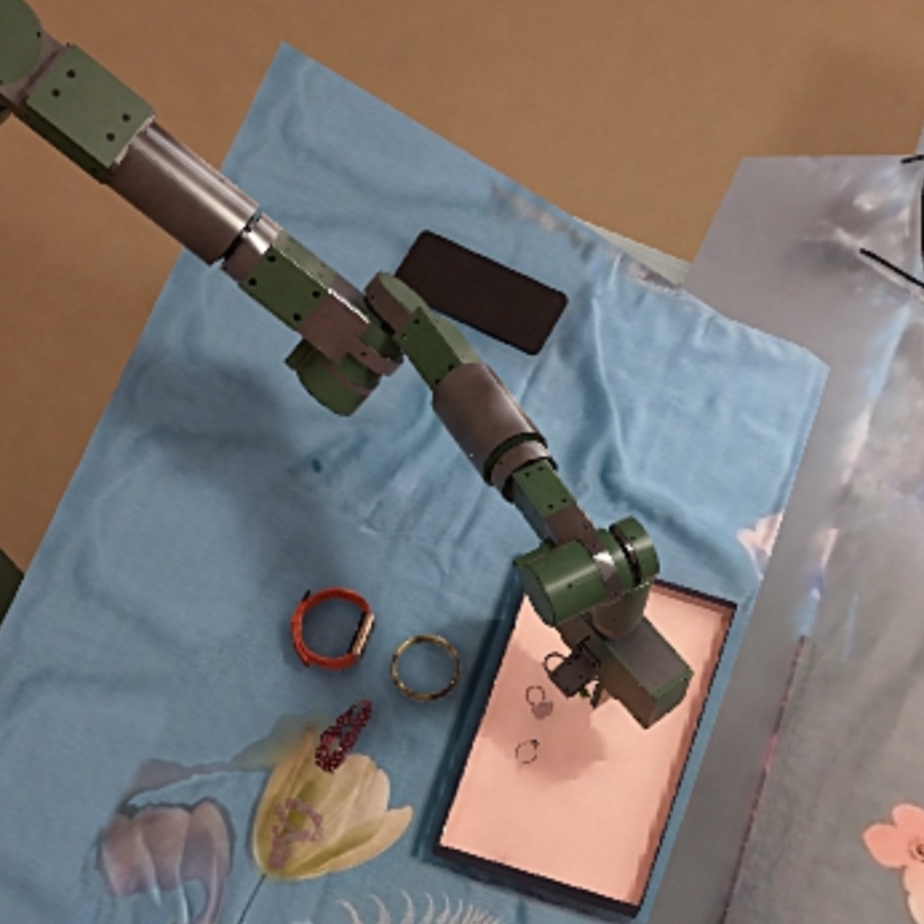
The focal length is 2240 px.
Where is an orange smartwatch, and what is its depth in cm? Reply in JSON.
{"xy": [305, 658], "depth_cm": 198.9}
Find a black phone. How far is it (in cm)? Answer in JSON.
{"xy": [484, 305], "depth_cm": 217.3}
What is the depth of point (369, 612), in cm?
200.7
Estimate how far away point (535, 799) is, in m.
1.974
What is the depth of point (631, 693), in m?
1.865
